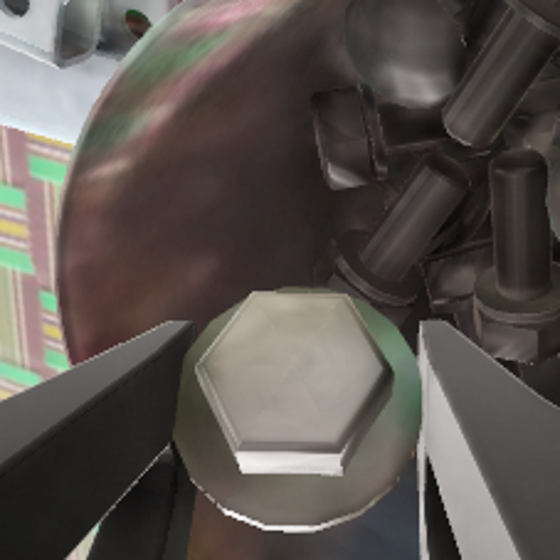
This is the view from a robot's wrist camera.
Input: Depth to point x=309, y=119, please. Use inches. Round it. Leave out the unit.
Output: 7
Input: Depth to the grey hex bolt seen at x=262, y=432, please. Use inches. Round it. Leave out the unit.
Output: 3
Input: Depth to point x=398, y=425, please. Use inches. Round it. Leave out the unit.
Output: 4
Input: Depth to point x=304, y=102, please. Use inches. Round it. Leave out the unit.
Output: 7
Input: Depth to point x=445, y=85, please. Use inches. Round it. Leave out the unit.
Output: 6
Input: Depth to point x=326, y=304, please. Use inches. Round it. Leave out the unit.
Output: 3
